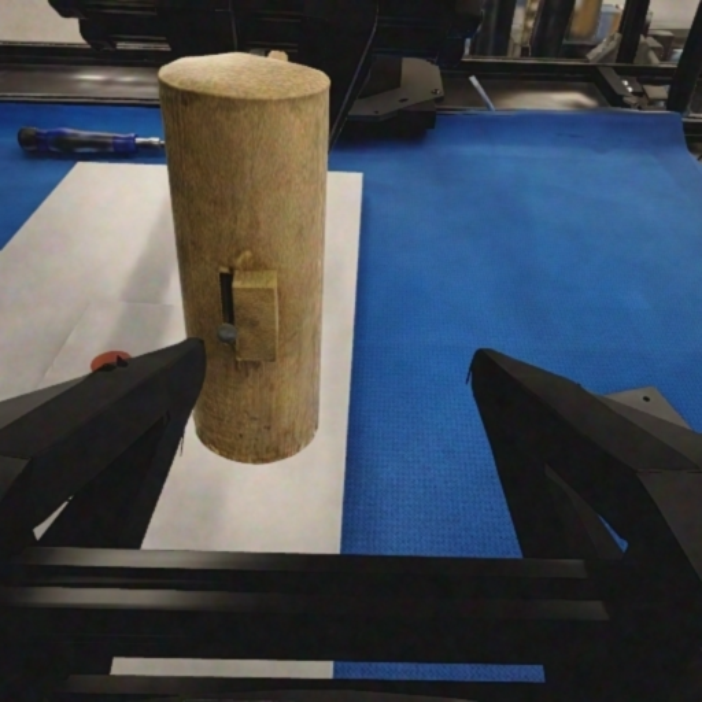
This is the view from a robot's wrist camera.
(1) Guess how far the wooden hammer @ [257, 276] is from the lens.
Solution: About 7 inches
(2) Please give distance of the spot at [69, 146] from the screwdriver @ [95, 140].
Solution: About 1 inch
(3) What's the distance from my viewpoint to the screwdriver @ [95, 140]?
Solution: About 22 inches
(4) How far is the wooden hammer @ [257, 276] to the spot at [440, 635]?
Solution: About 4 inches
(5) closest to cam between the spot at [77, 6] and the spot at [62, 283]?
Solution: The spot at [77, 6]
(6) Report the depth value at the spot at [645, 147].
Solution: About 23 inches
(7) How far away does the spot at [217, 125] sit from the point where this was shot?
Solution: About 6 inches
(8) Compare the spot at [440, 635] with the spot at [69, 146]: which one is closer to the camera?
Solution: The spot at [440, 635]
